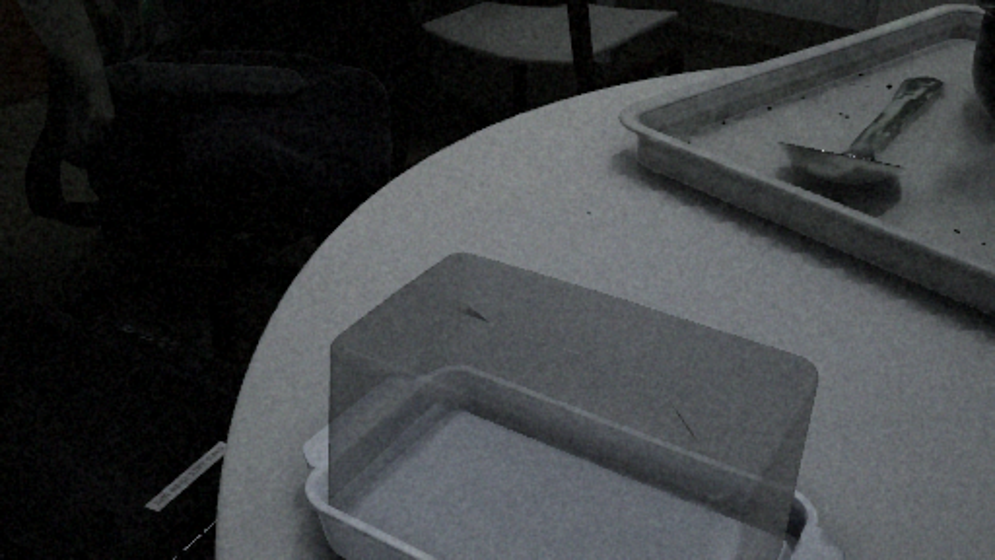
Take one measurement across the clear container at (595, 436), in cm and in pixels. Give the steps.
Real span ≈ 14.2 cm
Edge pixels: (330, 379), (796, 480)
Apparent span = √((796 − 330)² + (480 − 379)²) = 477 px
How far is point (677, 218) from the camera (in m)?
0.557
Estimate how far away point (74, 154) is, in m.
1.318
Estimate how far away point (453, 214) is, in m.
0.554
